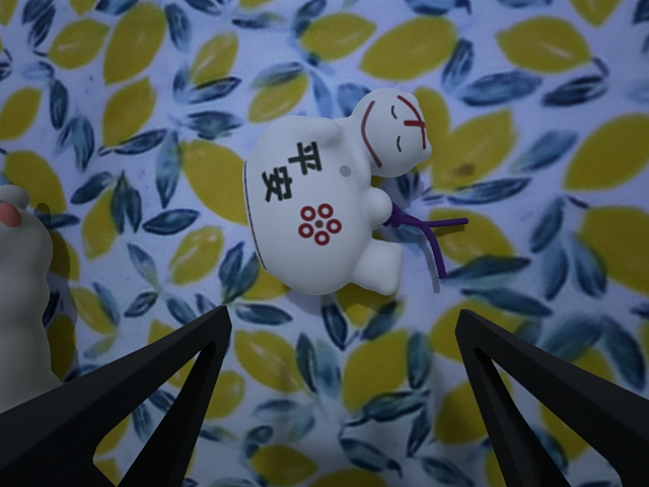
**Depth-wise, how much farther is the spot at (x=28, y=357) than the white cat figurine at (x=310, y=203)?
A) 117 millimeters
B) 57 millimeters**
B

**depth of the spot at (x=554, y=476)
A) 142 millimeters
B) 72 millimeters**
B

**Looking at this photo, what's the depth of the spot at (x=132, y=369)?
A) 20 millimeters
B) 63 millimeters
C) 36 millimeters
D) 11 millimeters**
B

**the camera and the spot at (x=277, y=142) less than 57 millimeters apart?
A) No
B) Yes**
A

